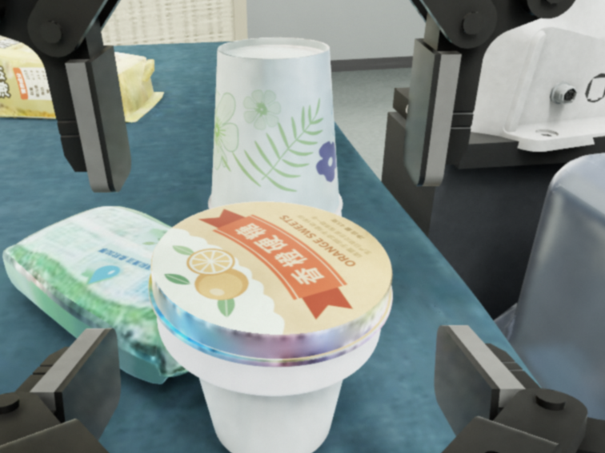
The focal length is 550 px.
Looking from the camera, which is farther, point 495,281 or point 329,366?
point 495,281

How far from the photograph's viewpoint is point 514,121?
439 mm

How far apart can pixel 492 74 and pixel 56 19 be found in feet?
1.24

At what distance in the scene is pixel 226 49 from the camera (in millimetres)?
271

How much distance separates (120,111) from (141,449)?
122mm

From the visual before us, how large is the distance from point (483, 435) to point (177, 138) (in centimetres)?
44.7

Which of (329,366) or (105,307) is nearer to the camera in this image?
(329,366)

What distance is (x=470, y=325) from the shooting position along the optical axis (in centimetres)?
26.4

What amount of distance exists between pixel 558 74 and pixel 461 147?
1.099ft

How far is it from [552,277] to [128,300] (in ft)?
0.99

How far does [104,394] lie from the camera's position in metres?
0.13

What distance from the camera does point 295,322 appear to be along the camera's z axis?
0.486ft

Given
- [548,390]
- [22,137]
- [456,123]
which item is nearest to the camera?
[548,390]

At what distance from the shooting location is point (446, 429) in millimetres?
209

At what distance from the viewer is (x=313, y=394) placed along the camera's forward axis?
174 millimetres

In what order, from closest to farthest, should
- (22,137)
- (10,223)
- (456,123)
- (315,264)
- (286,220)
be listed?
(456,123) → (315,264) → (286,220) → (10,223) → (22,137)

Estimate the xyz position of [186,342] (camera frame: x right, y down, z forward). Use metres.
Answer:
(-0.033, 0.033, 0.152)

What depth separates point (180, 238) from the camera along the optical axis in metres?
0.18

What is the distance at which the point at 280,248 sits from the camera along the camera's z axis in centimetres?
17.9

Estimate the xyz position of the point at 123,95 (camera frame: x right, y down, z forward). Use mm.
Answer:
(-174, -127, 526)

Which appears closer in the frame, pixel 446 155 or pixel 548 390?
pixel 548 390

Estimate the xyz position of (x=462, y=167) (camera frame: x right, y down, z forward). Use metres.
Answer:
(0.125, -0.046, 0.440)

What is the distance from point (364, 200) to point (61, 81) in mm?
266
